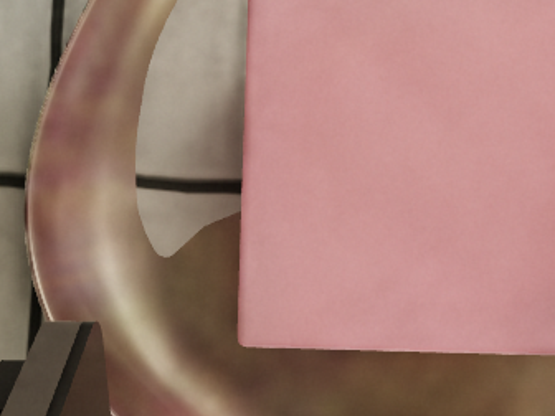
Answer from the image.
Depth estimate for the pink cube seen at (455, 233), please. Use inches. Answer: approximately 5.3 in
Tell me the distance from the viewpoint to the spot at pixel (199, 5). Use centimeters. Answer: approximately 18.7 cm
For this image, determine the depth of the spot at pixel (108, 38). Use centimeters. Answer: approximately 18.4 cm
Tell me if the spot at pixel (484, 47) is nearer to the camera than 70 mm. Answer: no
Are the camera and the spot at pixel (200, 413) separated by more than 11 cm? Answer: yes
